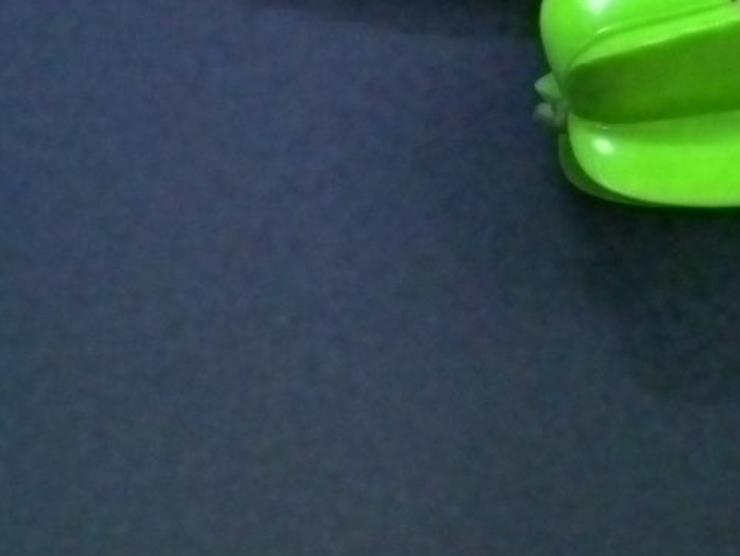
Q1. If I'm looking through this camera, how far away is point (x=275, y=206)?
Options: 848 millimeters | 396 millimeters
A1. 848 millimeters

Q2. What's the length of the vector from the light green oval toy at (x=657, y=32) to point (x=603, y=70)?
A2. 10 millimeters

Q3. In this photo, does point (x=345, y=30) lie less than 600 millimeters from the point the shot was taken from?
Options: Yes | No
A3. No

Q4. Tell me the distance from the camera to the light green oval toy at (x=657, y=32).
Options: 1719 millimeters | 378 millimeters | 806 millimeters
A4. 806 millimeters

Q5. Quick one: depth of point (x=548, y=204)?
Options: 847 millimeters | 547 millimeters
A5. 847 millimeters

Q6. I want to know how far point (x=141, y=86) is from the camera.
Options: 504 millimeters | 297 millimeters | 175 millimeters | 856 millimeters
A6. 856 millimeters

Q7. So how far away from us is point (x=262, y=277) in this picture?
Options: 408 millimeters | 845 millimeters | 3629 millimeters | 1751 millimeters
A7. 845 millimeters

